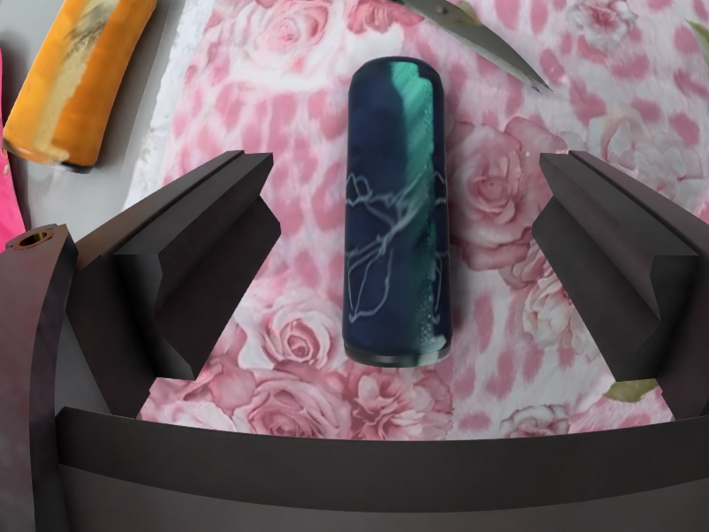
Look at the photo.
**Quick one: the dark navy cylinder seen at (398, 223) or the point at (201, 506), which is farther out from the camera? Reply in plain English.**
The dark navy cylinder seen at (398, 223) is more distant.

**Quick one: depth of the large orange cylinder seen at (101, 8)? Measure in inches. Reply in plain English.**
The camera is 6 in from the large orange cylinder seen at (101, 8).

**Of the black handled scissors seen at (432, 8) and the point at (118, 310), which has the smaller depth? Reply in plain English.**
Going with the point at (118, 310).

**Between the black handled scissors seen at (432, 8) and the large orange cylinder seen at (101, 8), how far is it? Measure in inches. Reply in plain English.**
5 in

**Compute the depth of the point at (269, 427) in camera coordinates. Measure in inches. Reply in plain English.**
Maybe 8 in.

